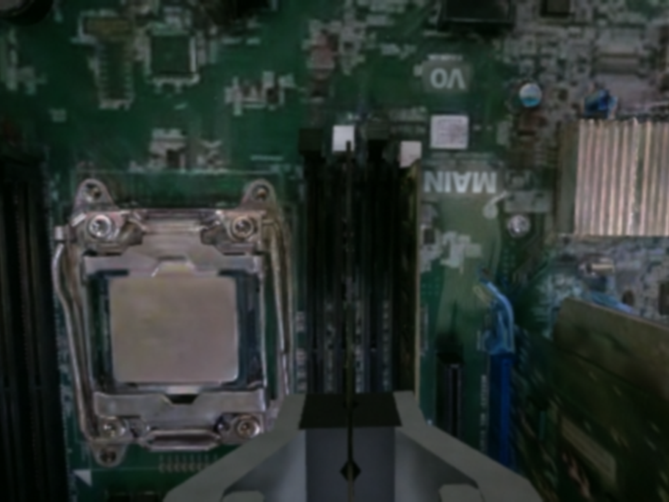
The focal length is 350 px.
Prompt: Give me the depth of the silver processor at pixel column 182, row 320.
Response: 124 mm.

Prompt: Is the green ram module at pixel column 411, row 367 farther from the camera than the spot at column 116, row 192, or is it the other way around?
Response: The spot at column 116, row 192.

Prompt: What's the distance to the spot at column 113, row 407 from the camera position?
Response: 127 mm.

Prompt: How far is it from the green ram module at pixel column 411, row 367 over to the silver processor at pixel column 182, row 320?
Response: 78 mm.

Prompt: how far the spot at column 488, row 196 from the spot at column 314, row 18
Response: 87 mm.

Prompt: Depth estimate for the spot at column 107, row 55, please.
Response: 126 mm.

